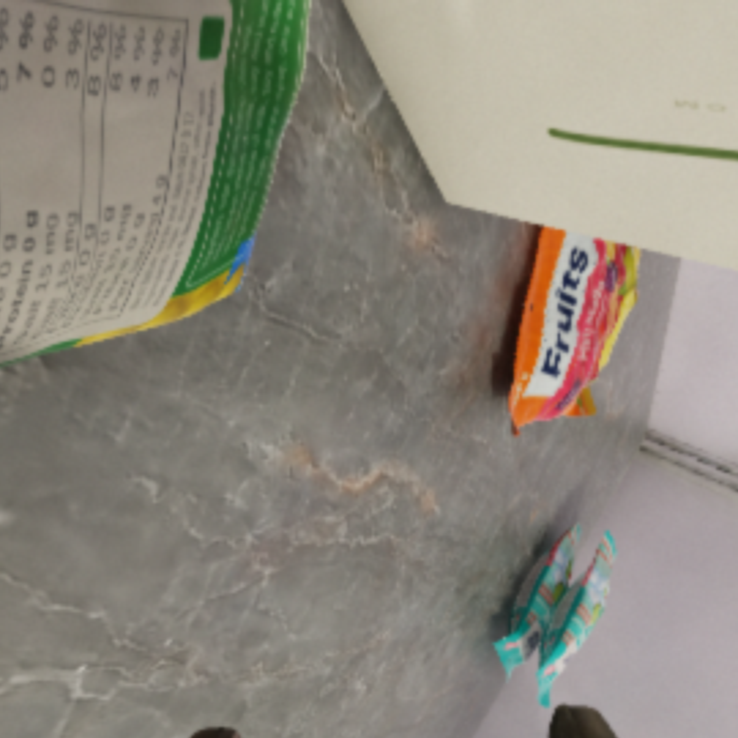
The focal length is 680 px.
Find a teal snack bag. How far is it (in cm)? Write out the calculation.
Position in the image: (515, 646)
Opposite edges: (503, 666), (578, 522)
Apparent span = sqrt((578 - 503)**2 + (666 - 522)**2) = 162 px
Physical span ~ 15.7 cm
Depth = focal length * physical span / apparent span = 680 * 15.7 / 162 = 65.9 cm
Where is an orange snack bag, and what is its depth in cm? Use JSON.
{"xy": [575, 332], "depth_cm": 39.4}
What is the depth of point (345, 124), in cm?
20.9
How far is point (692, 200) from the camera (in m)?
0.195
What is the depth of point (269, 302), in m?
0.213
